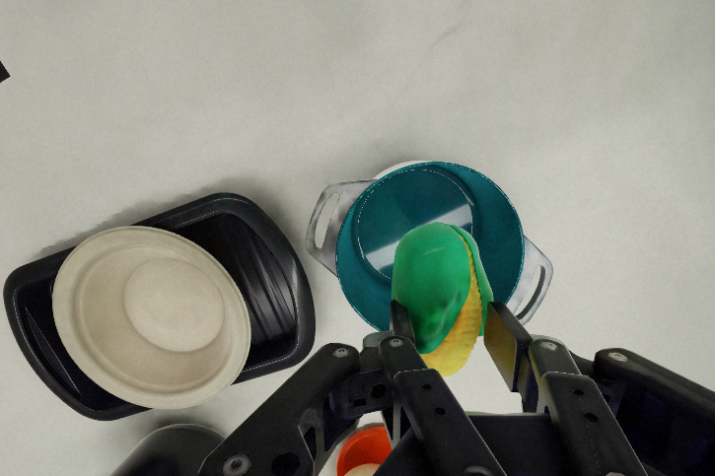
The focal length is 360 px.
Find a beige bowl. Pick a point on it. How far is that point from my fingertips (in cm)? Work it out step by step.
Where the fingertips would meet: at (444, 319), depth: about 16.6 cm
Beige bowl: at (112, 302), depth: about 31.2 cm
Ahead = object depth - fingertip depth = 31.2 - 16.6 = 14.6 cm
Right of the fingertips: about -25.2 cm
Down from the fingertips: about 1.2 cm
Straight-line distance = sqrt(ahead^2 + right^2 + down^2) = sqrt(14.6^2 + (-25.2)^2 + 1.2^2) = 29.1 cm
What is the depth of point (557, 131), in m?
0.267
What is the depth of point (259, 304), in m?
0.315
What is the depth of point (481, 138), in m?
0.271
